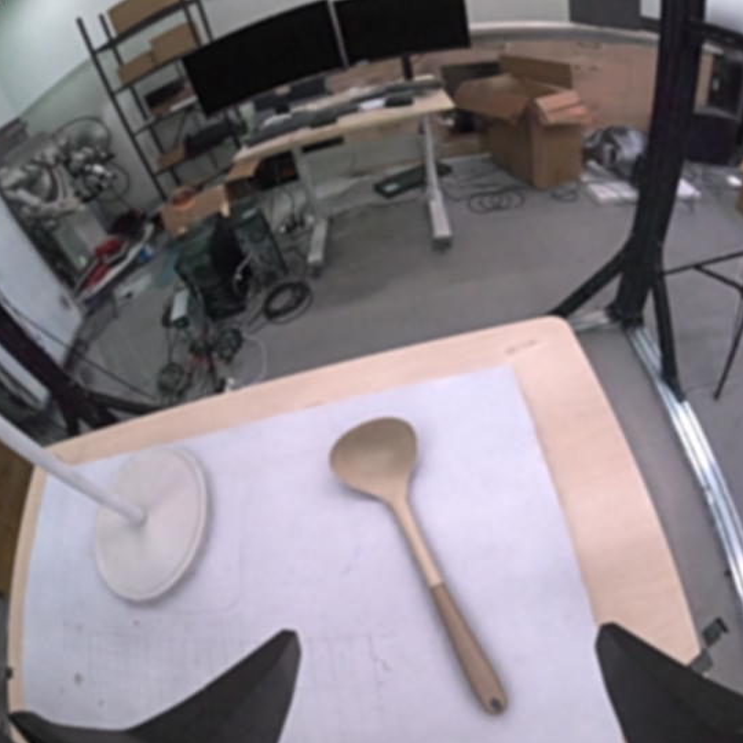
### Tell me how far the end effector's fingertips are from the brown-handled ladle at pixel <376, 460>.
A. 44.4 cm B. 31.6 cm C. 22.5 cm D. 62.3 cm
B.

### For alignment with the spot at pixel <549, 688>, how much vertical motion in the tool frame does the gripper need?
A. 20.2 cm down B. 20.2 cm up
A.

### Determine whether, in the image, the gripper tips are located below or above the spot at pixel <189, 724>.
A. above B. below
A.

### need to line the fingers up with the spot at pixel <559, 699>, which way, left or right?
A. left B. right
B.

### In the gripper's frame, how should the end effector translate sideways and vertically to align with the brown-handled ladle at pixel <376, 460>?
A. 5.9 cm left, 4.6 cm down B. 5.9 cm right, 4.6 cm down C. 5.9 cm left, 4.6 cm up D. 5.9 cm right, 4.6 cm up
A.

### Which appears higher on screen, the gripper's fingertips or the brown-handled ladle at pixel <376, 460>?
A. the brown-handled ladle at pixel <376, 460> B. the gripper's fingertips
A.

